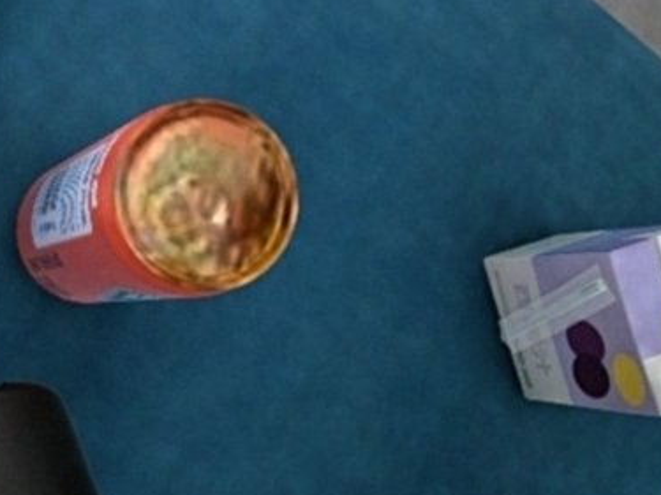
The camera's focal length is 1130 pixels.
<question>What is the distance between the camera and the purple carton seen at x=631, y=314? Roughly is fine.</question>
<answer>45 cm</answer>
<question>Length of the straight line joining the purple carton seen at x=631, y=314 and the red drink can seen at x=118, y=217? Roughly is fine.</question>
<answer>22 cm</answer>
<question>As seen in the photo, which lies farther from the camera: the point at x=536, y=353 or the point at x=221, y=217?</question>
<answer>the point at x=536, y=353</answer>
